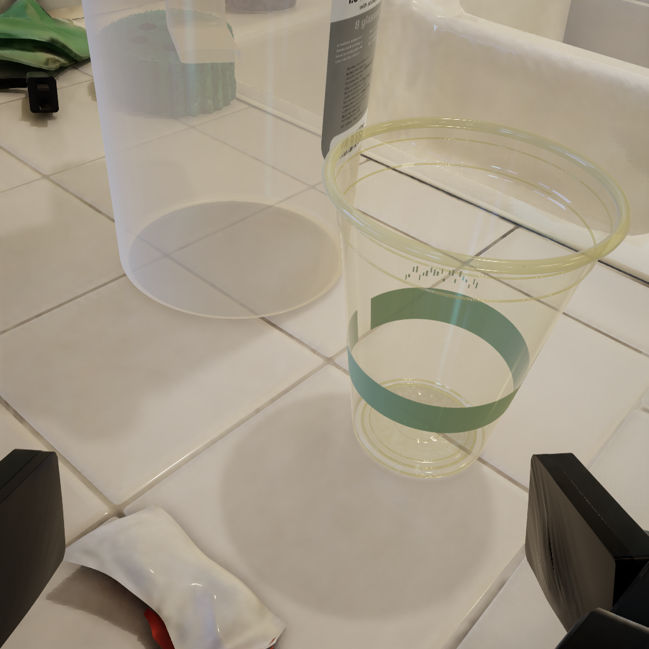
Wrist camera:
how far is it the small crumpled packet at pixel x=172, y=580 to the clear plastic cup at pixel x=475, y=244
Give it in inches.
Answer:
6.2
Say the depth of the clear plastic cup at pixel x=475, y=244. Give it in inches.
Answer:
10.6
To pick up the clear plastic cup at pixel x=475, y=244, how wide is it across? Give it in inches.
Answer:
3.0
